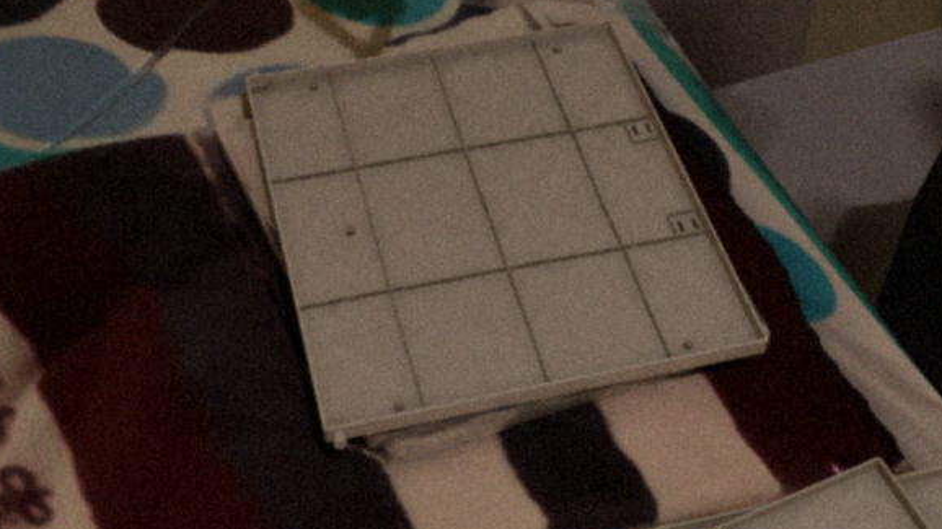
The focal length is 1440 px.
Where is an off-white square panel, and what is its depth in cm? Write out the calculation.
Pixel: (537, 214)
Endpoints: (285, 263), (685, 172)
Apparent size = √((685 - 285)² + (263 - 172)²) = 410 px
Real size ≈ 24.7 cm
Depth = focal length × real size / apparent size = 1440 × 24.7 / 410 = 86.8 cm
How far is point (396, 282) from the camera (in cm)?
81.2
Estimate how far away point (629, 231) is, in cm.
84.0
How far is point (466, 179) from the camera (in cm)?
86.5
